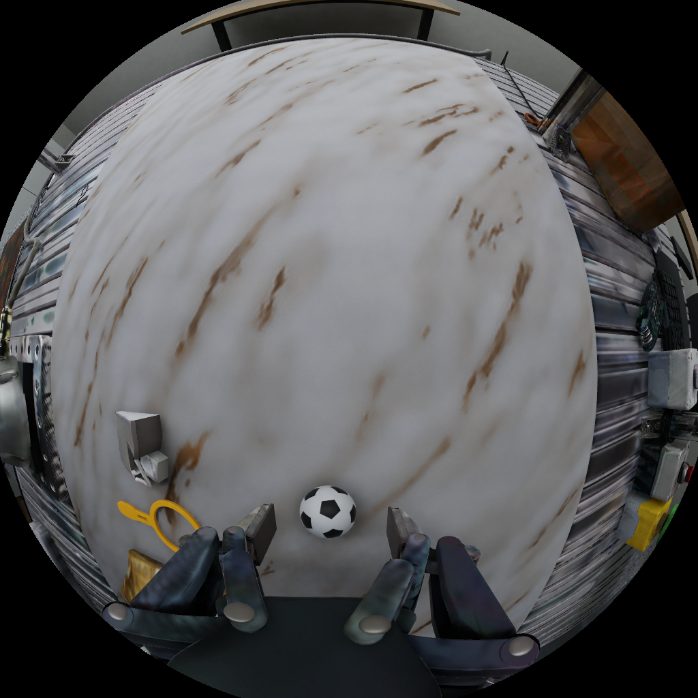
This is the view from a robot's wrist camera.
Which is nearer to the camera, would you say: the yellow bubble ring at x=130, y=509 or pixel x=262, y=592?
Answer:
pixel x=262, y=592
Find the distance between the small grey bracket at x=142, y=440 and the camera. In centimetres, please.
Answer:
12.4
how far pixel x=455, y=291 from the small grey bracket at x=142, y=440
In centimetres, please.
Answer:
24.1
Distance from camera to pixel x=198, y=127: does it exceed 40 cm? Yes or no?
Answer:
No
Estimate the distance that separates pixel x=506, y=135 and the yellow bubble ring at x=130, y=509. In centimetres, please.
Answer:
55.5
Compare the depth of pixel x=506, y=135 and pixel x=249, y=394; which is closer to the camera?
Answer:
pixel x=249, y=394
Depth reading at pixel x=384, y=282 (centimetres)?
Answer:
15.8
